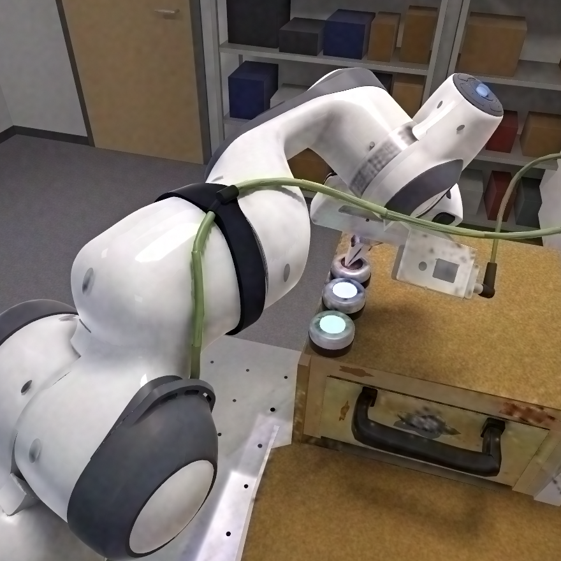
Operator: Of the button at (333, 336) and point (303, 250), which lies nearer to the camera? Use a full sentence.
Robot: Of the button at (333, 336) and point (303, 250), the one in front from the camera's view is point (303, 250).
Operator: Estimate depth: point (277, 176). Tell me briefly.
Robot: Looking through the camera, point (277, 176) is about 40.8 centimeters away.
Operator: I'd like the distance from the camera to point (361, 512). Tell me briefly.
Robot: The camera depth at point (361, 512) is 81.4 centimeters.
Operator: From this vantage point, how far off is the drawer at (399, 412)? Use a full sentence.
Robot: The drawer at (399, 412) appears at a camera distance of 80.5 centimeters.
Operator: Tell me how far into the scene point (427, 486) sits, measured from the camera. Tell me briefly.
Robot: The range from the camera to point (427, 486) is 84.9 centimeters.
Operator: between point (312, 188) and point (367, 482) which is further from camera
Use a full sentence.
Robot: Between point (312, 188) and point (367, 482), the greater distance from the camera belongs to point (367, 482).
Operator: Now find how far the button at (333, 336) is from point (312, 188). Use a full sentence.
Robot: As the crow flies, point (312, 188) to the button at (333, 336) is 38.7 centimeters.
